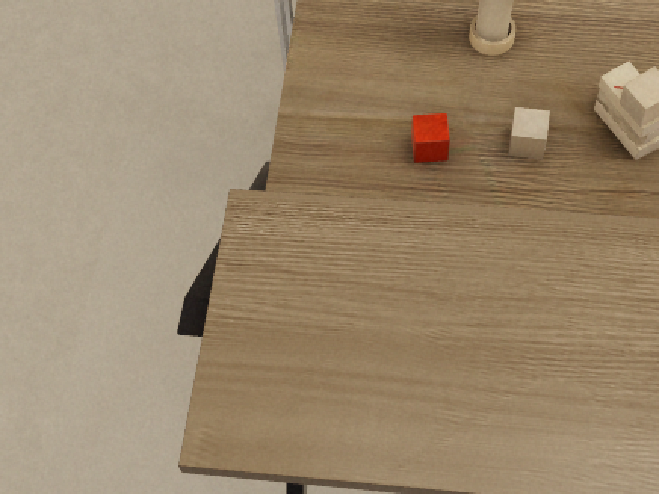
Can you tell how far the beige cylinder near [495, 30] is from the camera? 36.4 inches.
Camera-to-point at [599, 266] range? 27.1 inches.
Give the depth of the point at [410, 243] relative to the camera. 27.7 inches.
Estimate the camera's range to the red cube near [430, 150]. 34.5 inches.
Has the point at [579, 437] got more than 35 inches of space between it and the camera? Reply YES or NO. NO.
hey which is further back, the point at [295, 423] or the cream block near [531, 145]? The cream block near [531, 145].
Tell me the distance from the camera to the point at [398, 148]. 35.5 inches.
